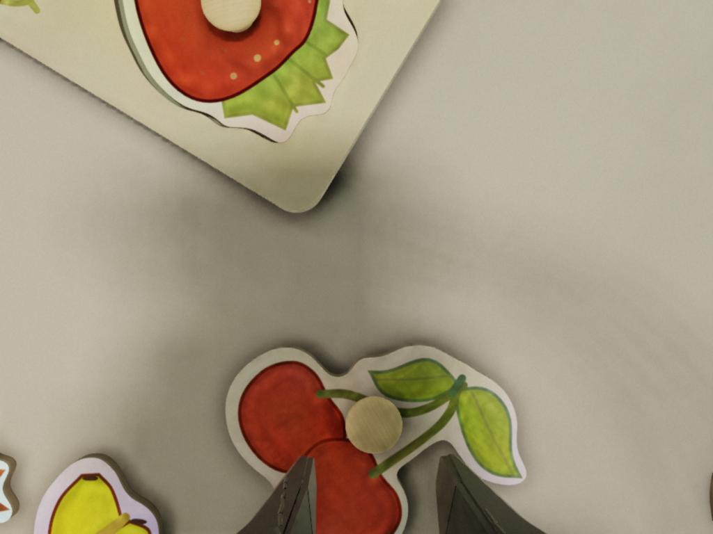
**Question:** From where this photo was taken, how far away is the point at column 3, row 334? Round it.
**Answer:** 0.16 meters.

**Question:** camera to the point at column 600, row 35 distance pls
Round it.
**Answer:** 0.16 meters.

**Question:** What's the camera depth reading for the point at column 684, row 380? Round it.
**Answer:** 0.16 meters.

**Question:** From the camera, how far is the point at column 428, row 44? Round it.
**Answer:** 0.16 meters.

**Question:** I'd like the distance from the camera to the point at column 605, row 30. Round it.
**Answer:** 0.16 meters.

**Question:** Find the depth of the point at column 5, row 487. Round it.
**Answer:** 0.16 meters.

